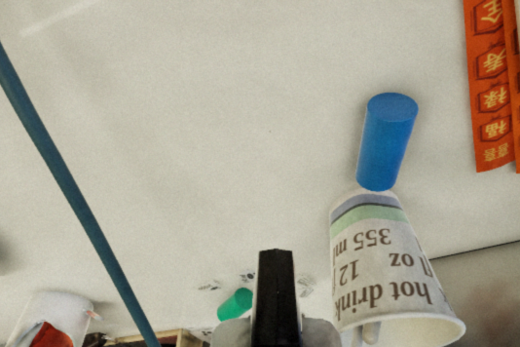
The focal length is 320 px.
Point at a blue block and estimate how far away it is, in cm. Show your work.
Location: (389, 154)
Edges: (367, 189), (397, 92)
Size in the image = √((397 − 367)² + (189 − 92)²) = 102 px
Actual size ≈ 6.6 cm
Depth = focal length × actual size ÷ size in the image = 320 × 6.6 ÷ 102 = 20.7 cm
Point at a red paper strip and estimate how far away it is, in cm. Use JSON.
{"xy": [487, 103], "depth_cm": 20.3}
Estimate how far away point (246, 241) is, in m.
0.335
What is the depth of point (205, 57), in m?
0.184
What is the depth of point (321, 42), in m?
0.178
